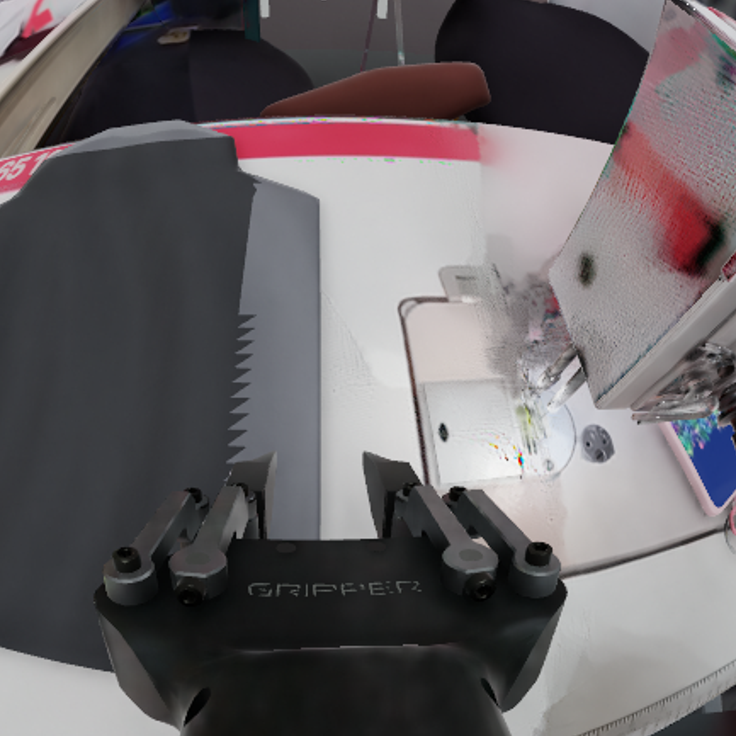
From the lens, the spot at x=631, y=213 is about 13 cm away.
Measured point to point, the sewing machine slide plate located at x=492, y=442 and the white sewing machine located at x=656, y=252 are 16 cm apart.
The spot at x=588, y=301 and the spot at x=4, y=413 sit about 31 cm from each other.
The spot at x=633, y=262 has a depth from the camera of 13 cm.
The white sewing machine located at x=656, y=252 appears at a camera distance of 12 cm.
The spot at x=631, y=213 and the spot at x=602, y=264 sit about 2 cm from each other.
